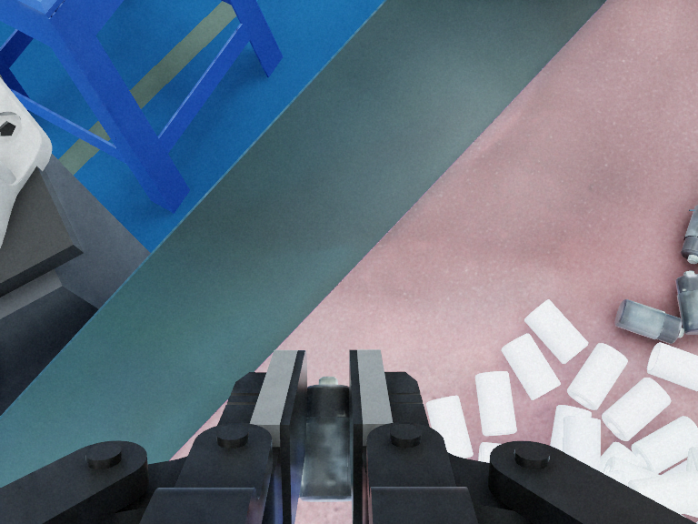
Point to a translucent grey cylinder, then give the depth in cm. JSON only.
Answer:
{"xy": [632, 314], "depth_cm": 29.2}

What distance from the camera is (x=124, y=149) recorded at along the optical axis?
1007 mm

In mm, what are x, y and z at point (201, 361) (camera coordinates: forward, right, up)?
(309, -65, -44)

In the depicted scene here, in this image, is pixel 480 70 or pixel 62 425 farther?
pixel 480 70

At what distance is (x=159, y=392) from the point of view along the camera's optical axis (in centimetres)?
30.5

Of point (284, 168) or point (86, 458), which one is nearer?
point (86, 458)

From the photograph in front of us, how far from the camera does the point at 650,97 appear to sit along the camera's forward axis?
0.335 metres

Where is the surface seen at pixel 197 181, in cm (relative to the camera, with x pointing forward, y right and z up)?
(116.9, -25.2, 13.4)

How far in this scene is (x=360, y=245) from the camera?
0.321m

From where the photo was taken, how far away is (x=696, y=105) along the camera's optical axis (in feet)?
1.089

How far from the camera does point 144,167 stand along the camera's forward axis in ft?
3.378

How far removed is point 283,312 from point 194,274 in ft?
0.148

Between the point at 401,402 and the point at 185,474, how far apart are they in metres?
0.047

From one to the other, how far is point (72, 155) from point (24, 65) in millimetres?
213

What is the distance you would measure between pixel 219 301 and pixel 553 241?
153mm

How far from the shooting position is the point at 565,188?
32.2 cm

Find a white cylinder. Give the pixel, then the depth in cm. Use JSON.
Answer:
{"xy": [494, 388], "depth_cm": 28.3}

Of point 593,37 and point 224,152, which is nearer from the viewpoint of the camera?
point 593,37

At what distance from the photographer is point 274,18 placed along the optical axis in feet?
4.142
